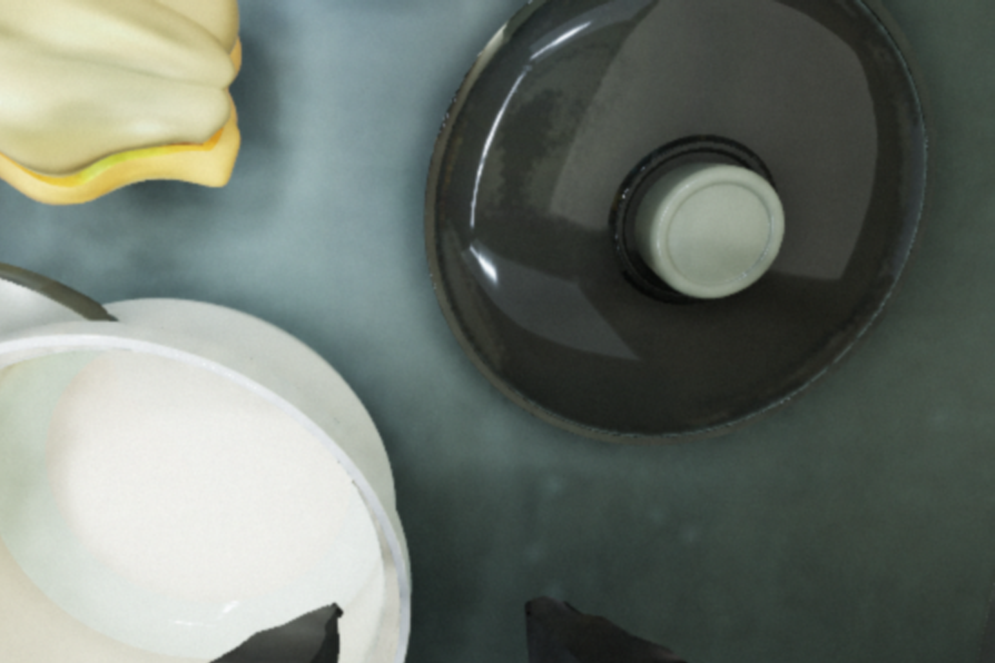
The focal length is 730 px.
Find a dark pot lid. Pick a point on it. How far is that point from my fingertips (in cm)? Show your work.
Where the fingertips would meet: pixel (432, 618), depth ≈ 13.1 cm
Dark pot lid: pixel (565, 247), depth ≈ 16.0 cm
Forward = object depth - fingertip depth = 16.0 - 13.1 = 2.9 cm
Right of the fingertips ≈ 3.0 cm
Down from the fingertips ≈ -7.1 cm
Total distance = √(forward² + right² + down²) = √(2.9² + 3.0² + (-7.1)²) = 8.2 cm
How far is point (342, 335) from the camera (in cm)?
18.3
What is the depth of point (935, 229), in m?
0.17
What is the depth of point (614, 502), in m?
0.20
